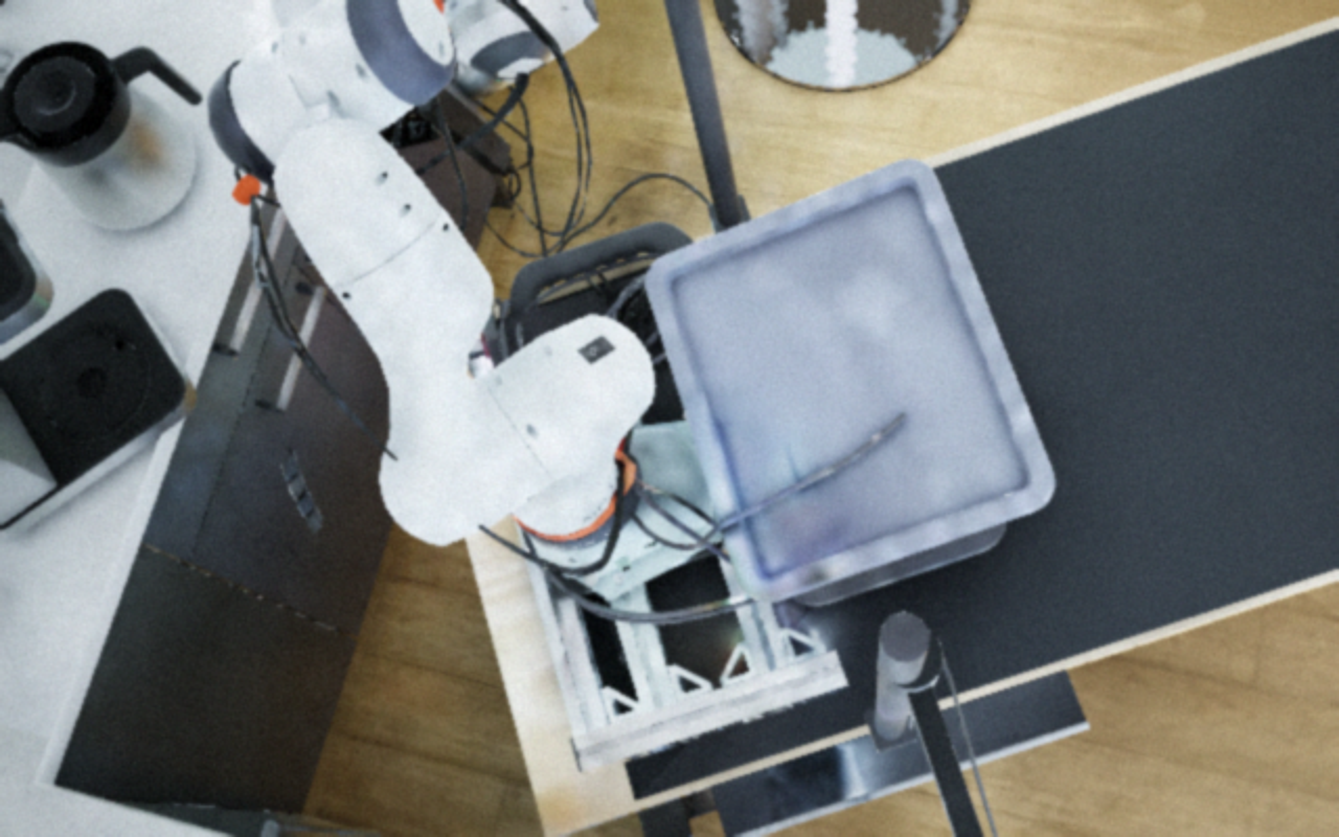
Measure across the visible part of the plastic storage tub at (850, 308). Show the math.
Actual span ≈ 36.7 cm
Edge pixels: (770, 211), (907, 556)
Span in the image = √((907 − 770)² + (556 − 211)²) = 371 px
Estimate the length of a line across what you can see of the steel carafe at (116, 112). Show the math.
Actual span ≈ 18.1 cm
Edge pixels: (52, 182), (165, 60)
Span in the image = √((165 − 52)² + (182 − 60)²) = 166 px
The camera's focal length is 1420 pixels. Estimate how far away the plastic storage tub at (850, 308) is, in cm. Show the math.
Distance from the camera = focal length × actual span / span in the image = 1420 × 36.7 / 371 = 140.5 cm
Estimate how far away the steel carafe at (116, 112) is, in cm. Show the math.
Distance from the camera = focal length × actual span / span in the image = 1420 × 18.1 / 166 = 154.8 cm
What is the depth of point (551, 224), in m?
2.592
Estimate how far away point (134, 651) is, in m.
1.622
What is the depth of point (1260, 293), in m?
1.558
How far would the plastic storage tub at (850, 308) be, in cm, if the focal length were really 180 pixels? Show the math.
Distance from the camera = focal length × actual span / span in the image = 180 × 36.7 / 371 = 17.8 cm
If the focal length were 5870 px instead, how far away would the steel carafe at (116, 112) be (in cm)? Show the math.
Distance from the camera = focal length × actual span / span in the image = 5870 × 18.1 / 166 = 640.0 cm
